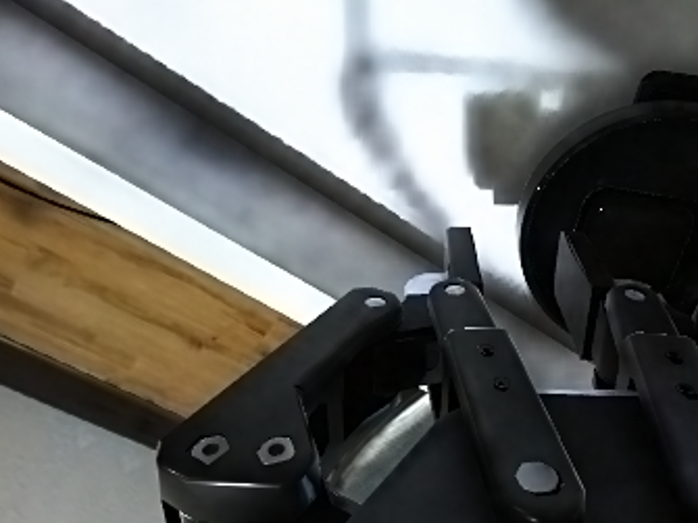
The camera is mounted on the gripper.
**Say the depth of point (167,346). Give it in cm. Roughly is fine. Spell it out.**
one hundred thirty-eight centimetres

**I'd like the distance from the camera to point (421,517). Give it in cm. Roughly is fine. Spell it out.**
eight centimetres

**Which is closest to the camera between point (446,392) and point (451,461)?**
point (451,461)

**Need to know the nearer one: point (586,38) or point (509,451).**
point (509,451)

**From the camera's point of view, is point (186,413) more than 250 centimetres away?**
no

